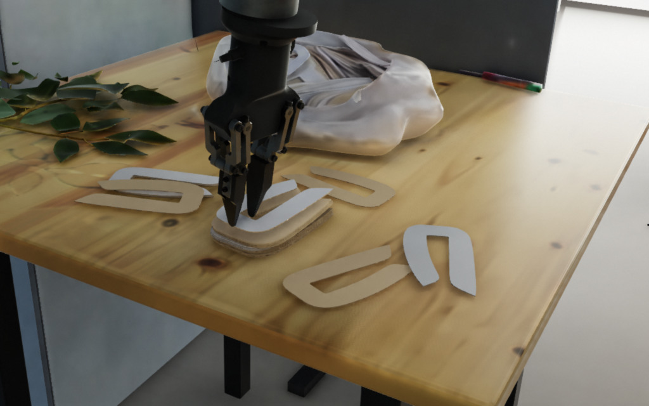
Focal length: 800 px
1. How far back from the lens is the green leafy branch at <22, 96>? Use a full sentence.
The camera is separated from the green leafy branch at <22, 96> by 1.069 meters.
2. Which has the lower depth value, pixel <494, 388> or the white bag at <395, 120>? Use a full sentence.
Comparing how far pixel <494, 388> and the white bag at <395, 120> are from the camera, the nearer is pixel <494, 388>.
3. Give me the direct distance from the white bag at <395, 120> to pixel <327, 379>. Use a full sentence.
The actual distance between the white bag at <395, 120> and pixel <327, 379> is close to 0.906 meters.
4. Depth comparison between pixel <314, 92> and pixel <327, 379>: which is farther? Use a full sentence.
Looking at pixel <314, 92> and pixel <327, 379>, the one further back is pixel <327, 379>.
5. Please tell me the depth of pixel <582, 198> as seen from the camera. Use a full sentence.
Looking through the camera, pixel <582, 198> is about 0.878 meters away.
6. How far is the green leafy branch at <22, 96> located from pixel <494, 388>? Use a full sentence.
The actual distance between the green leafy branch at <22, 96> and pixel <494, 388> is close to 0.770 meters.
7. Which is nearer to the camera, would you say: pixel <513, 403> or pixel <428, 152>? Use a full sentence.
Of pixel <513, 403> and pixel <428, 152>, the camera is closer to pixel <428, 152>.
